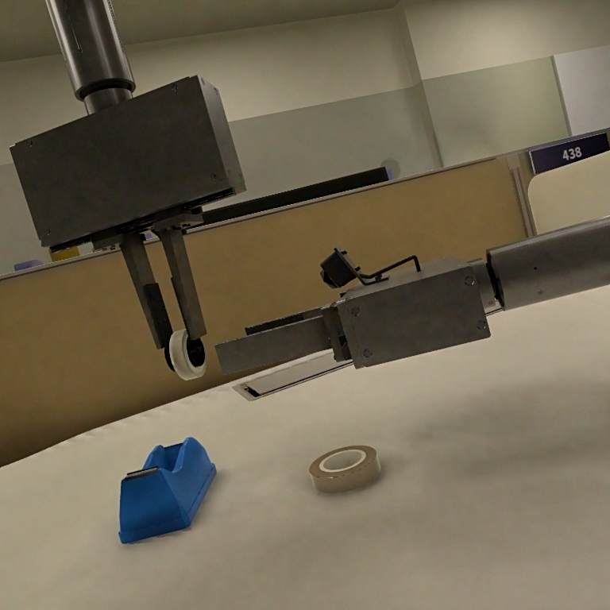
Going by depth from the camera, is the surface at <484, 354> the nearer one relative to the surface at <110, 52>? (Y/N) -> N
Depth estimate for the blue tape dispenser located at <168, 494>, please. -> It's about 0.379 m away.
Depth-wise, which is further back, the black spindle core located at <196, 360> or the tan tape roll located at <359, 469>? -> Farther: the black spindle core
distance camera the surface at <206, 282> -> Somewhere near 0.897 m.
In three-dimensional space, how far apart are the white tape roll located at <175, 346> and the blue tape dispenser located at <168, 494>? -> The distance is about 0.109 m.
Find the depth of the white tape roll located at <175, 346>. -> 0.405 m or so.
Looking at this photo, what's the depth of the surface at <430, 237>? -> Looks like 1.034 m.
